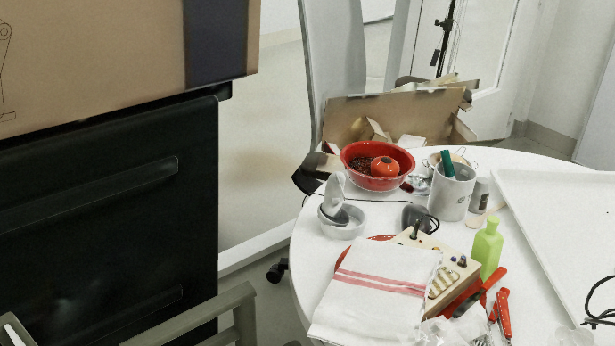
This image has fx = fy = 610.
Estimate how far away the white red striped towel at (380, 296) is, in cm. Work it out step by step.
True size ≈ 15.2 cm
Opposite edges: (332, 279), (424, 311)
Apparent size = sqrt((424 - 332)^2 + (311 - 279)^2) = 97 px
Depth = focal length * true size / apparent size = 610 * 15.2 / 97 = 95.6 cm
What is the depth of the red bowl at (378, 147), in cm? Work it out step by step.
True size ≈ 15.5 cm
Opposite edges: (344, 166), (415, 166)
Apparent size = 415 - 344 = 71 px
Depth = focal length * true size / apparent size = 610 * 15.5 / 71 = 133.2 cm
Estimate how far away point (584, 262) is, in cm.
113.0
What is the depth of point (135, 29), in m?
1.058
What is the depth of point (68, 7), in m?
0.962
